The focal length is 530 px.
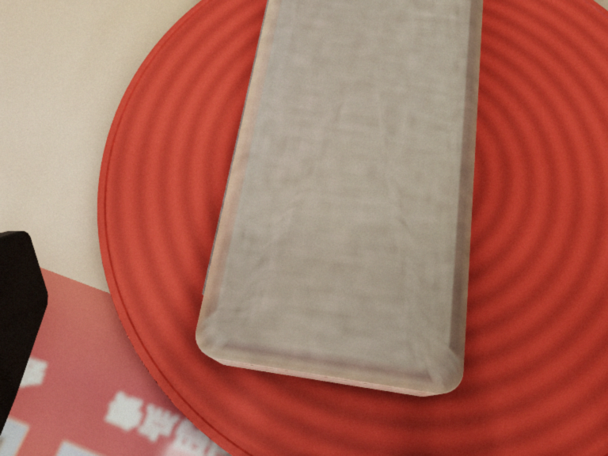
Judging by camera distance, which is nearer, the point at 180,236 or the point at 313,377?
the point at 313,377

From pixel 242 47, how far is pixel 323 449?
0.121 m

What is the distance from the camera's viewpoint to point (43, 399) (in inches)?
5.36

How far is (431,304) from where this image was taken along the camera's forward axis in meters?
0.113

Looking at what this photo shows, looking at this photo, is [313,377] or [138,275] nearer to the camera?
[313,377]

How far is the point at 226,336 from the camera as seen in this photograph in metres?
0.112

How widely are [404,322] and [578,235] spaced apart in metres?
0.067

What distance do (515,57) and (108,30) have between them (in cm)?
13.2

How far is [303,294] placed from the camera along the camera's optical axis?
11.5cm

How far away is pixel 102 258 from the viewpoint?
0.145 metres

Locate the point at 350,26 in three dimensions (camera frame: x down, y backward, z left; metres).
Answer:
(-0.053, -0.138, -0.012)

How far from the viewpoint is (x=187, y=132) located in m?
0.158

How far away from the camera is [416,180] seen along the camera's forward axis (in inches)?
4.85

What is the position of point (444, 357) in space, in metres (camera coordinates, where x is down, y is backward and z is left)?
(0.027, -0.110, -0.029)

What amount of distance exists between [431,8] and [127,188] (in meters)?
0.097

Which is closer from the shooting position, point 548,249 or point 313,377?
point 313,377

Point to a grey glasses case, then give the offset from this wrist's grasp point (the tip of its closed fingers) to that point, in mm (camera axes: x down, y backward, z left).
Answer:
[305,225], offset (-7, -32, 6)

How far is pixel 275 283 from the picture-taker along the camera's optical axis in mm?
115
